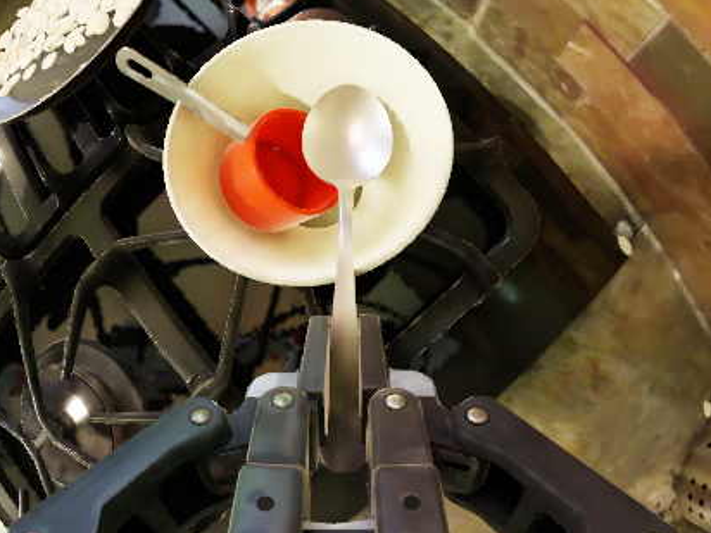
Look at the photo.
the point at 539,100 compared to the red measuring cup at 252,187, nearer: red measuring cup at 252,187
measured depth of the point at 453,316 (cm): 24
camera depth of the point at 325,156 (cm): 18
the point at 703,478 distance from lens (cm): 23
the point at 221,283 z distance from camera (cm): 27
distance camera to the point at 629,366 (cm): 27
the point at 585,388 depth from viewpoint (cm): 27
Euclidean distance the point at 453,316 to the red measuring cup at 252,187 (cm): 14
